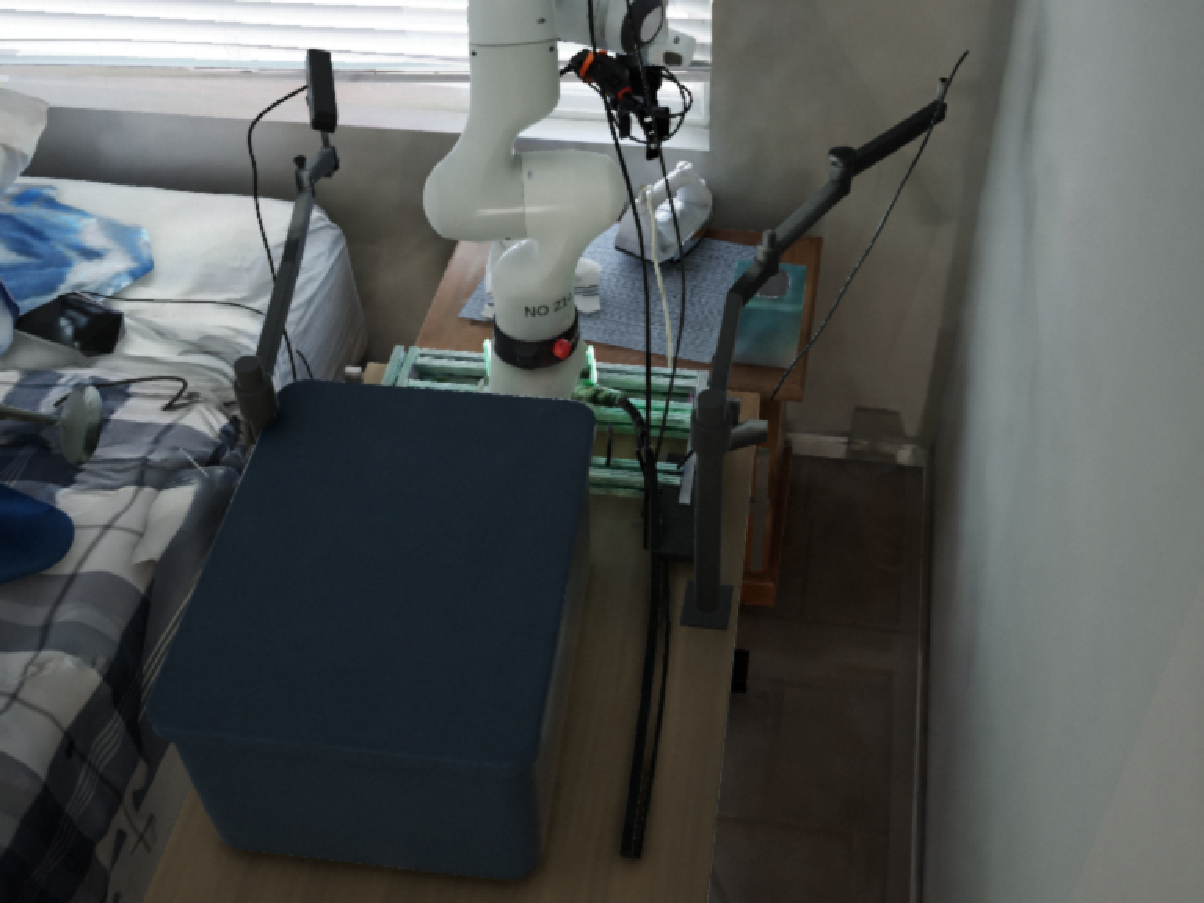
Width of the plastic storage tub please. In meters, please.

0.42 m

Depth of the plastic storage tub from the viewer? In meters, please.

1.44 m

